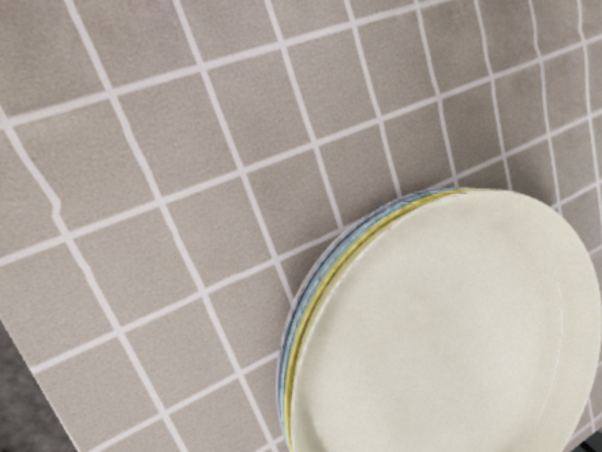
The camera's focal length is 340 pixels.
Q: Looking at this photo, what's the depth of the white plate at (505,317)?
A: roughly 196 mm
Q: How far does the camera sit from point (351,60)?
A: roughly 172 mm
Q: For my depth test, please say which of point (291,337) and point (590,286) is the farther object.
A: point (590,286)
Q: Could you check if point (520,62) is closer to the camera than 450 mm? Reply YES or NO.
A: YES
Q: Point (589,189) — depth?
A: roughly 244 mm
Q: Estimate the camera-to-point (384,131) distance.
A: roughly 183 mm
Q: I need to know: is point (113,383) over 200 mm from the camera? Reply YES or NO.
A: NO
